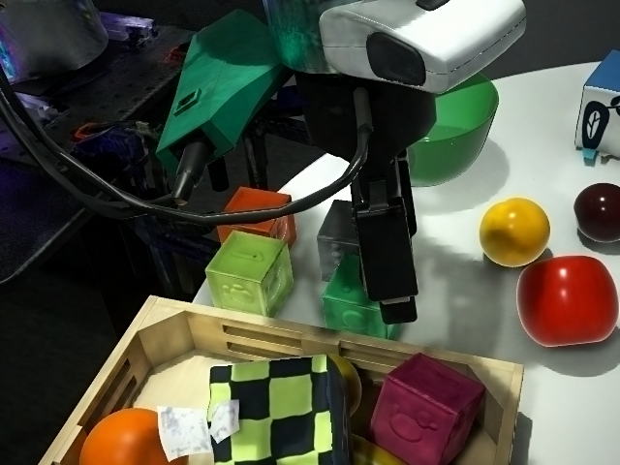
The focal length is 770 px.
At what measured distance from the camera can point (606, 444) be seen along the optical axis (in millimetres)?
549

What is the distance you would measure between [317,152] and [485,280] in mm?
1485

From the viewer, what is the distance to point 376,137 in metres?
0.404

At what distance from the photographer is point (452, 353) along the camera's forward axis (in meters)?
0.557

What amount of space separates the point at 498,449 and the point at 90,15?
67.0cm

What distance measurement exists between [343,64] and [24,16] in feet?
1.918

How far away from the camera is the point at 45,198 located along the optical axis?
2.467 feet

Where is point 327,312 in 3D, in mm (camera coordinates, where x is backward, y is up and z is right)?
(-623, -65, 15)

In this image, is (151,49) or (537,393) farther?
(151,49)

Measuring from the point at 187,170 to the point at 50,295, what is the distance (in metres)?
1.564

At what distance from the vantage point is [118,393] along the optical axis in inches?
23.20

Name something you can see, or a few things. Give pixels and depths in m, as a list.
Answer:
- pink cube (435,418): 0.503 m
- red fruit (581,295): 0.569 m
- yellow fruit (520,235): 0.653 m
- checkered cube (288,392): 0.463 m
- light yellow-green cube (260,289): 0.636 m

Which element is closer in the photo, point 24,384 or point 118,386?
point 118,386

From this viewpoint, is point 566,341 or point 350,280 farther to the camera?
point 350,280

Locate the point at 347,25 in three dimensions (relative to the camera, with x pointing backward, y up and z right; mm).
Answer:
(-351, 95, 17)

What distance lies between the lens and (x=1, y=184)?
2.544 feet

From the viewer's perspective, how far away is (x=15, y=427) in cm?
152.0

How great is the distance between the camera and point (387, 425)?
1.717ft
